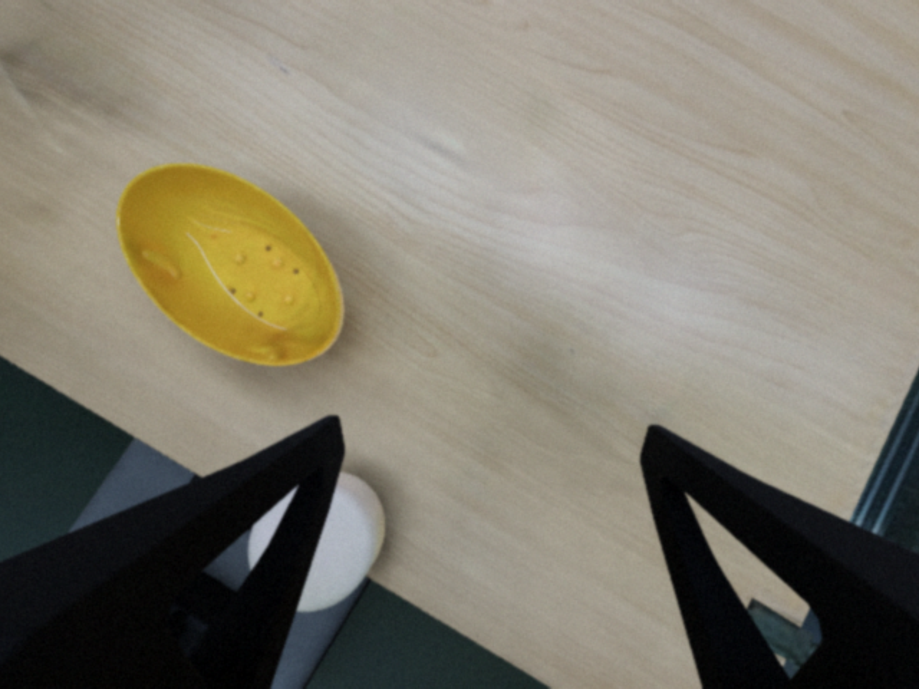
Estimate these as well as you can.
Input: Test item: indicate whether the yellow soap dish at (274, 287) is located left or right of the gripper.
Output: left
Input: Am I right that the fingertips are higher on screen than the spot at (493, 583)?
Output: yes
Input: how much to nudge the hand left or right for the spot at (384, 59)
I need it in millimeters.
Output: left by 75 millimeters
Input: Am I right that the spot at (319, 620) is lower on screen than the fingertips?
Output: yes
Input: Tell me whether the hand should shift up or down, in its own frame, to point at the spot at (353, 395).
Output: down
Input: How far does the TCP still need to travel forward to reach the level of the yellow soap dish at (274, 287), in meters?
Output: about 0.124 meters
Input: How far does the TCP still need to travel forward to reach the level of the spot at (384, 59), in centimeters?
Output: about 23.5 centimeters
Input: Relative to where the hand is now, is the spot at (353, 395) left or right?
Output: left
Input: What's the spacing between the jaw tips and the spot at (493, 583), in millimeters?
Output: about 167 millimeters
